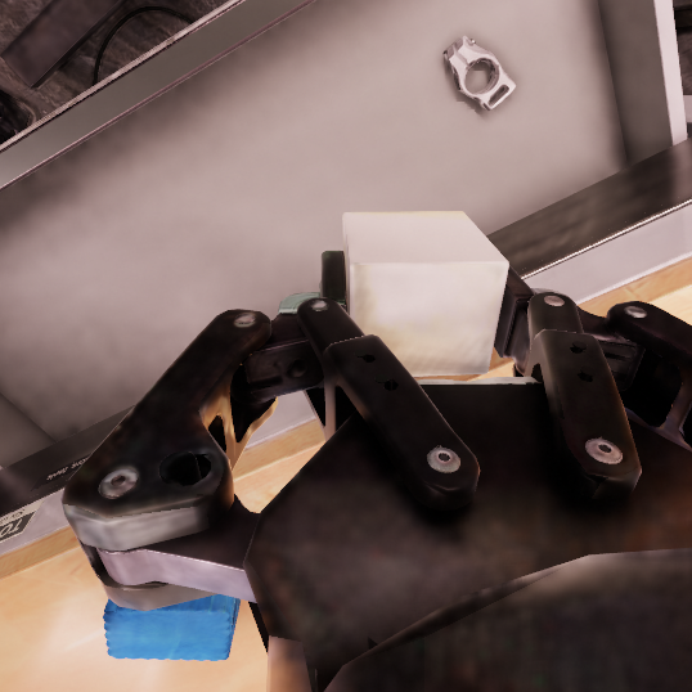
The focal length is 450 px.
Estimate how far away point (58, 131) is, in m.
0.267
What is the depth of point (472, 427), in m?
0.083
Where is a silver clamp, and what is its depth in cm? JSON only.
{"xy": [455, 53], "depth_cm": 31.4}
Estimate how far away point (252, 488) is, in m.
0.230
